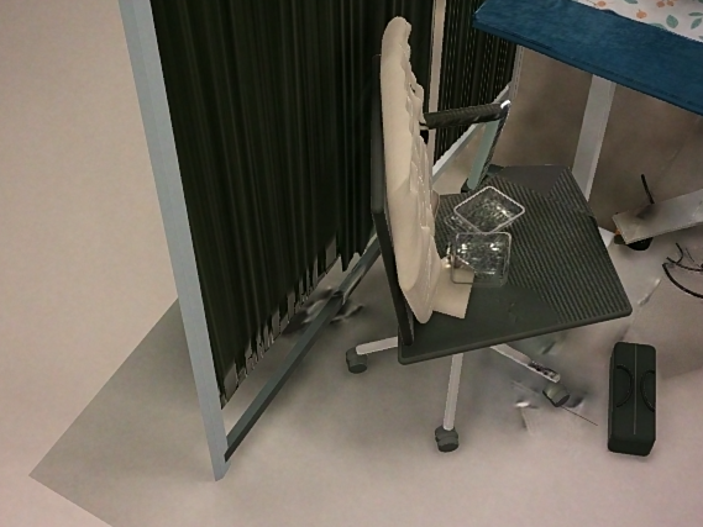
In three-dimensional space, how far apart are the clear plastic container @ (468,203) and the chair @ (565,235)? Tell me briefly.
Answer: Estimated: 0.23 m.
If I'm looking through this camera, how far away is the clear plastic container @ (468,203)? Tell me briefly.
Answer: Looks like 2.59 m.
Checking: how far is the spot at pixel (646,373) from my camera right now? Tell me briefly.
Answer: Its depth is about 2.69 m.
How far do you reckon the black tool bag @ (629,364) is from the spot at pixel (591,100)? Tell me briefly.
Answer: About 0.66 m.
